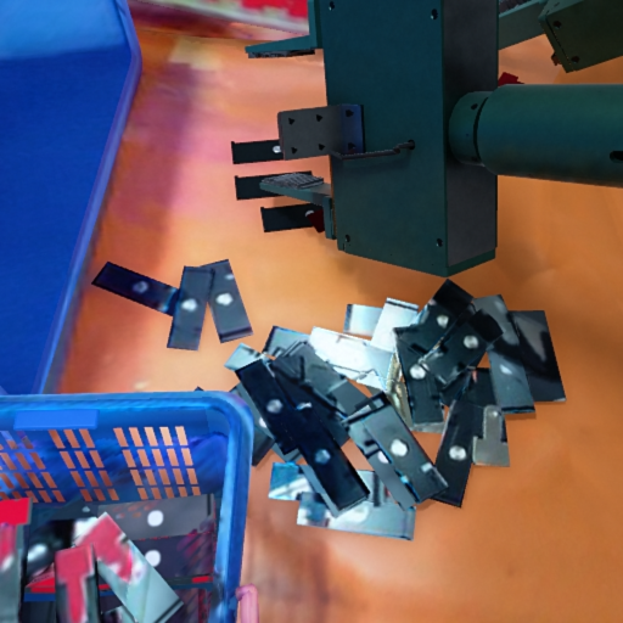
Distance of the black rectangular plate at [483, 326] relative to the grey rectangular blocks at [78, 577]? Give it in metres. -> 0.273
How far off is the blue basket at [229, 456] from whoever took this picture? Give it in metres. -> 0.327
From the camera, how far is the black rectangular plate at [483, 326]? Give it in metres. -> 0.464
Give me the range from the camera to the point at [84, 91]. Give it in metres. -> 0.564
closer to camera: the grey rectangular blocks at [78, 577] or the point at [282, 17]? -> grey rectangular blocks at [78, 577]
